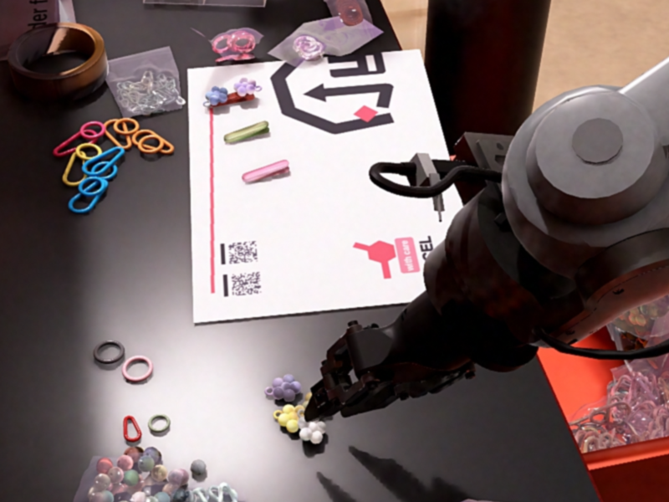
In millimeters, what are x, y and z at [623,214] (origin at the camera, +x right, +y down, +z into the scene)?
(130, -16, 463)

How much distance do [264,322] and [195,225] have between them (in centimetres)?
12.5

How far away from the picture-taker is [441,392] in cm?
76.8

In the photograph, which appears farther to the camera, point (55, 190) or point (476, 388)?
point (55, 190)

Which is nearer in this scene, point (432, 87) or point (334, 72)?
point (334, 72)

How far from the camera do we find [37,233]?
2.903 ft

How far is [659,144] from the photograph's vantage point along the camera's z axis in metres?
0.458

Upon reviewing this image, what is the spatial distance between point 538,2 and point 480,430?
1.635 feet

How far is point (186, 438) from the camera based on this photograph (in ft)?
2.436

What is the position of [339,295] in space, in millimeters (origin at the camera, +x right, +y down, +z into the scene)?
(4, 37, 830)

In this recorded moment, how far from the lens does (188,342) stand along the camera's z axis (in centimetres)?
80.2

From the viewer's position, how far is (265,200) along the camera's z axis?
905 millimetres

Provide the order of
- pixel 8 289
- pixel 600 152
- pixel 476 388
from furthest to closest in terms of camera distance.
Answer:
1. pixel 8 289
2. pixel 476 388
3. pixel 600 152

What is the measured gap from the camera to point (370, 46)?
3.473 ft

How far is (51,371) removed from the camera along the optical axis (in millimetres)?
784

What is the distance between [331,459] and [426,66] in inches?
21.98

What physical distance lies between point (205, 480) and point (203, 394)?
0.074 metres
